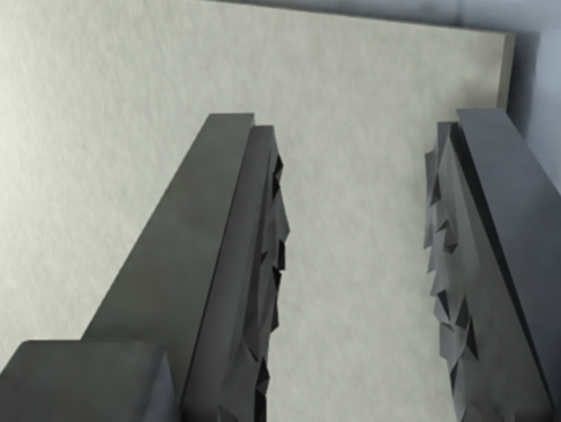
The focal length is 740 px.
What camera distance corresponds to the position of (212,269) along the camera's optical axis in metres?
0.049

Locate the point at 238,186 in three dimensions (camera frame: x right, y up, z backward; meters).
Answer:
(-0.003, 0.002, -0.060)

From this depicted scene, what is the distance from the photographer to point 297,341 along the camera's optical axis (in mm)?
121

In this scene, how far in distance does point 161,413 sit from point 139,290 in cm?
1.4

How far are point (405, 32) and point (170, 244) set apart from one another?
0.053 m

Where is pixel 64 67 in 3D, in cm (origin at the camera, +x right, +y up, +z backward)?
(-4.3, 2.9, -15.3)

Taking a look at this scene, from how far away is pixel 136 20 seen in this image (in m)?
0.133

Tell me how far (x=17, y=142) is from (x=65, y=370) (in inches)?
6.14

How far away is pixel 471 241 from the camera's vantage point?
0.170 feet

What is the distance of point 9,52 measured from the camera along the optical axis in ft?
0.553

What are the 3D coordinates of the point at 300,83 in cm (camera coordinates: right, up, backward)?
(0.3, 1.8, -10.7)

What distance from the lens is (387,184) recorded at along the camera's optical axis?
0.098 m

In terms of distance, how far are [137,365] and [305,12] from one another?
0.079m

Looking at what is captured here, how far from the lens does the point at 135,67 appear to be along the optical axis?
136 mm

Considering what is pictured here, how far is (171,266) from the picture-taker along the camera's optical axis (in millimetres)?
50

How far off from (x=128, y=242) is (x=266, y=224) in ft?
0.313

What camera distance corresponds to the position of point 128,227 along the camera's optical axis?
0.151 meters
